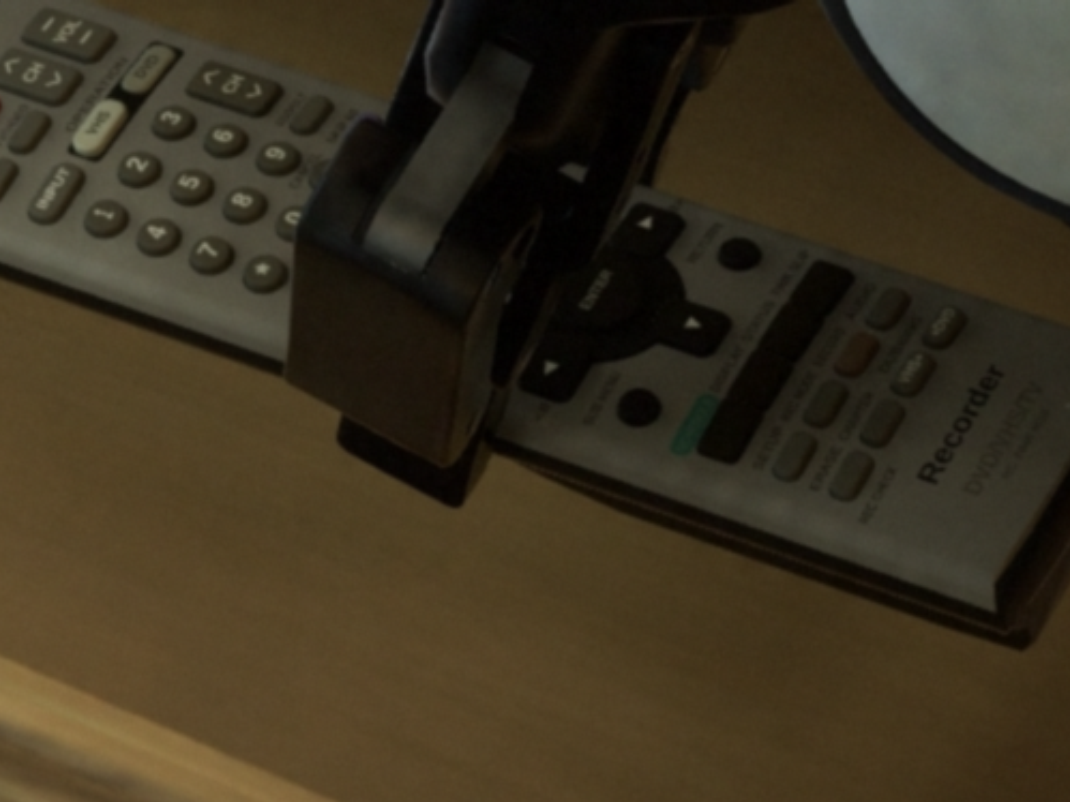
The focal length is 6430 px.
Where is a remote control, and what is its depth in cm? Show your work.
Pixel: (783, 414)
Edges: (775, 568), (877, 261)
Span in the image = sqrt((877 - 775)^2 + (568 - 261)^2) = 324 px
Actual span: about 4.9 cm
Depth = focal length * actual span / span in the image = 6430 * 4.9 / 324 = 97.2 cm
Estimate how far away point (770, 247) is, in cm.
95.6
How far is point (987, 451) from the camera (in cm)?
92.6
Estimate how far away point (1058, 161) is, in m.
0.671
